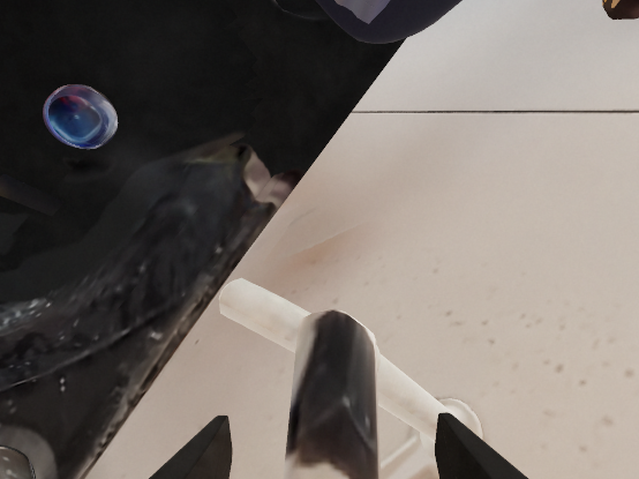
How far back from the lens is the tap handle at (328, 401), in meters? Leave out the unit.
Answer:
0.098
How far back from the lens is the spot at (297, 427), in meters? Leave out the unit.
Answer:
0.099
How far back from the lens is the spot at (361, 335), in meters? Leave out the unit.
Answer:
0.118
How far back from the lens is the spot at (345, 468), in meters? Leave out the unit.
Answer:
0.091
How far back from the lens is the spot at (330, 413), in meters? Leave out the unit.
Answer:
0.096
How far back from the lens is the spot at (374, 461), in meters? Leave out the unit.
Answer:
0.101
